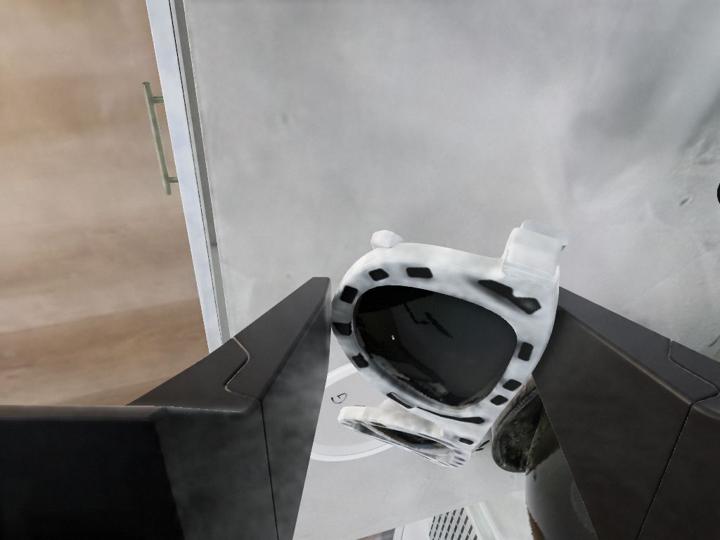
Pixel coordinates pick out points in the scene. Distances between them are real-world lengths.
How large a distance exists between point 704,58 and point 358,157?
187 millimetres

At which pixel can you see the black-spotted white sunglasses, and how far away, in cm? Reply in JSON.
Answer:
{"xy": [470, 319], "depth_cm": 9.2}

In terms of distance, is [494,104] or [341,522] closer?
[494,104]

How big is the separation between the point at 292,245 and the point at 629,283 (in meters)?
0.259

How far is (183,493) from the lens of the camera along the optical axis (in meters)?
0.040

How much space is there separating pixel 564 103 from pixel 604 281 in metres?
0.157

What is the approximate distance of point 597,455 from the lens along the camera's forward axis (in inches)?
3.10

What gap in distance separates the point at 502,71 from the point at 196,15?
130 mm

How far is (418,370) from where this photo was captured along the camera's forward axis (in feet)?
0.349

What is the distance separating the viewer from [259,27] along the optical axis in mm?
177

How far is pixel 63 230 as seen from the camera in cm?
83.9

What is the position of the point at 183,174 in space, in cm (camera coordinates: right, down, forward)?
(-16.0, -8.7, 44.1)

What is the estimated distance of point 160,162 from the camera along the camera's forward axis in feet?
1.827

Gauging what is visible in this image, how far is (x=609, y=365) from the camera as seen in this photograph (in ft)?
0.244

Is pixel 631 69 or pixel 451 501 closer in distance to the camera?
pixel 631 69

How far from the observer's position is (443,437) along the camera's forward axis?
126 millimetres

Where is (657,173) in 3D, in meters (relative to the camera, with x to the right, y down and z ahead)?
(0.178, -0.058, 0.291)

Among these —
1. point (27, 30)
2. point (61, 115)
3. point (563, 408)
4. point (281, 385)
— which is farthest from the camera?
point (61, 115)
